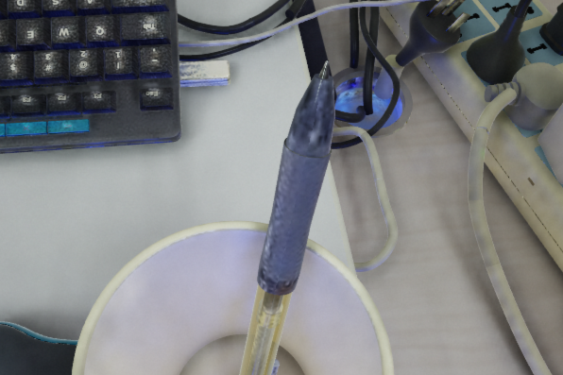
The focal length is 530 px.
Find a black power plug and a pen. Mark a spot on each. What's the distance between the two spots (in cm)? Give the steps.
Black power plug: at (437, 35), depth ~ 33.4 cm
Pen: at (264, 322), depth ~ 14.4 cm
Difference in the image plane ~ 18.7 cm
Depth difference = 33.4 - 14.4 = 19.0 cm
Total distance = sqrt(difference in the image plane**2 + depth difference**2) = sqrt(18.7**2 + 19.0**2) = 26.7 cm
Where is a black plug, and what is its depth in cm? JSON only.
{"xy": [503, 52], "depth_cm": 33.3}
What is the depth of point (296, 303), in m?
0.167
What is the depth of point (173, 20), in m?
0.291
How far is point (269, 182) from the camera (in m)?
0.286
